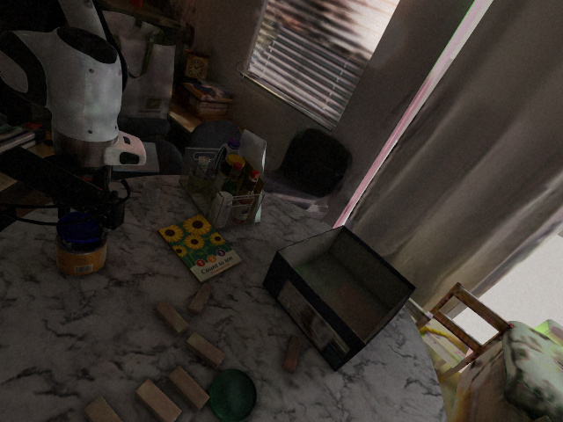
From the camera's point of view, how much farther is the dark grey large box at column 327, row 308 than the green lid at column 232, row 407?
11.3 cm
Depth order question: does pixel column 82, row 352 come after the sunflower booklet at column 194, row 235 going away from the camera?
No
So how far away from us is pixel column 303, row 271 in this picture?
83.9 cm
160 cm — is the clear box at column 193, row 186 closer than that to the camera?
Yes
